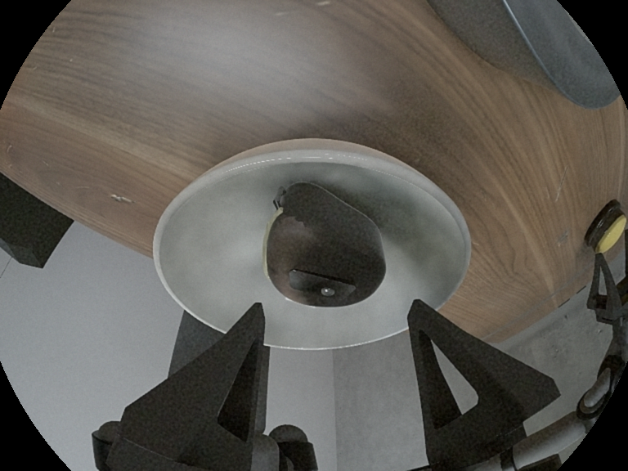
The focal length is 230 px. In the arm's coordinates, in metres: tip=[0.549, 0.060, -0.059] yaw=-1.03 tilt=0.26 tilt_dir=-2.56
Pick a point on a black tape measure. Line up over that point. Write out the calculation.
Black tape measure: pixel (326, 231)
Going straight down, the gripper lands at: (337, 287)
Offset right in the picture ≈ -0.007 m
Offset up in the picture ≈ 0.033 m
Picture right, in the arm's axes = (cos(yaw), sin(yaw)) = (cos(-1.03), sin(-1.03)) = (0.515, -0.857)
Picture up, in the arm's axes = (-sin(yaw), cos(yaw)) = (0.857, 0.515)
Move = offset right · picture right + offset up · picture up = -0.007 · (0.515, -0.857) + 0.033 · (0.857, 0.515) = (0.025, 0.023) m
Goal = tip + move = (0.549, 0.060) + (0.025, 0.023) = (0.574, 0.083) m
Distance to move = √(0.025² + 0.023²) = 0.034 m
Already lined up (within 0.02 m)? 0.034 ≥ 0.02, so no
